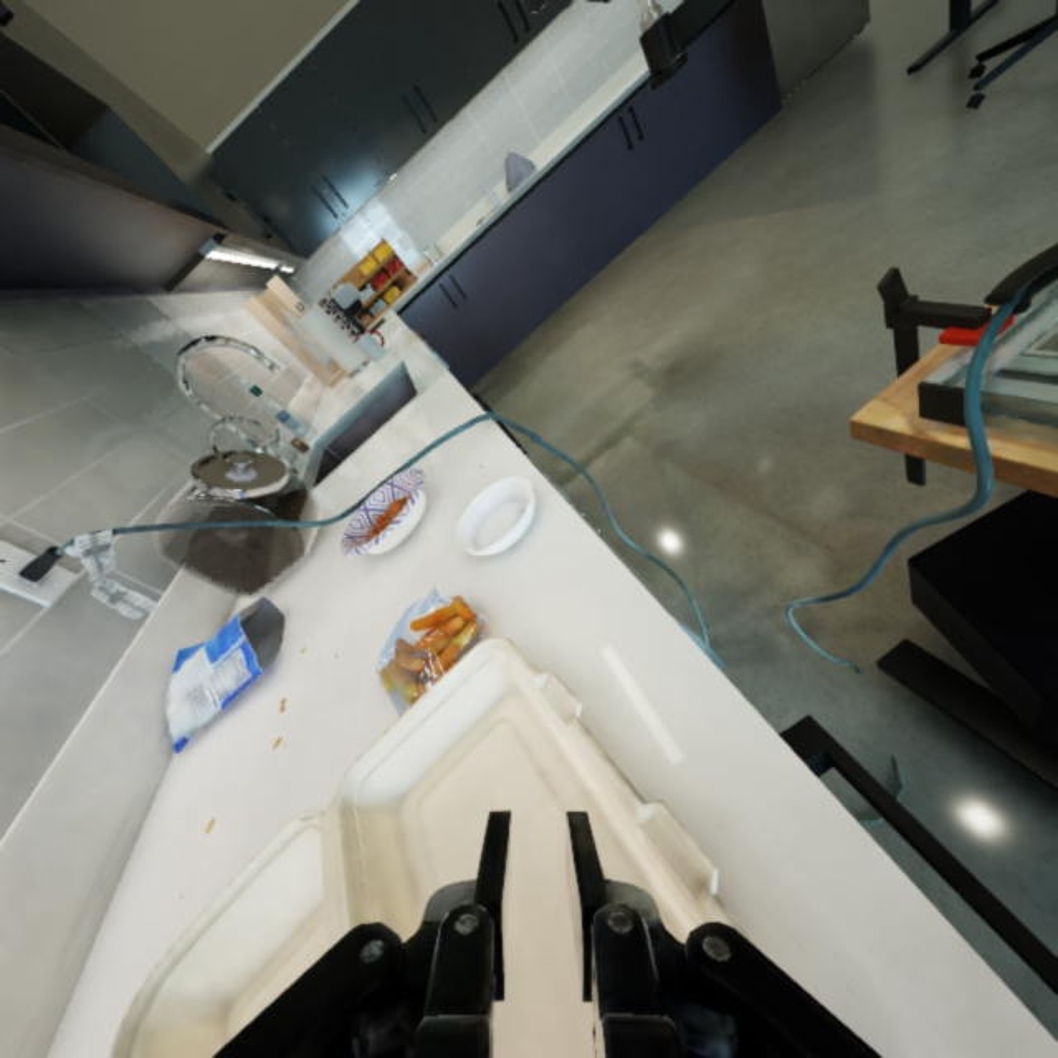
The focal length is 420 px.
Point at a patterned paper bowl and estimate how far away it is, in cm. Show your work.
Location: (404, 511)
Endpoints: (347, 557), (424, 479)
Apparent size = sqrt((424 - 347)^2 + (557 - 479)^2) = 110 px
True size: about 13.4 cm
Depth = focal length * true size / apparent size = 420 * 13.4 / 110 = 51.2 cm
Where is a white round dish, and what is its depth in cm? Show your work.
Location: (503, 526)
Endpoints: (463, 551), (530, 484)
Apparent size = sqrt((530 - 463)^2 + (551 - 484)^2) = 95 px
True size: about 9.1 cm
Depth = focal length * true size / apparent size = 420 * 9.1 / 95 = 40.2 cm
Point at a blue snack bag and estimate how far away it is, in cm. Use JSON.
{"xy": [253, 637], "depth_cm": 60.4}
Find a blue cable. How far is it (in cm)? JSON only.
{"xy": [93, 559], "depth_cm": 54.0}
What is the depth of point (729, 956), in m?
0.083
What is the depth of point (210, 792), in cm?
42.7
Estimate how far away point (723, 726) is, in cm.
19.7
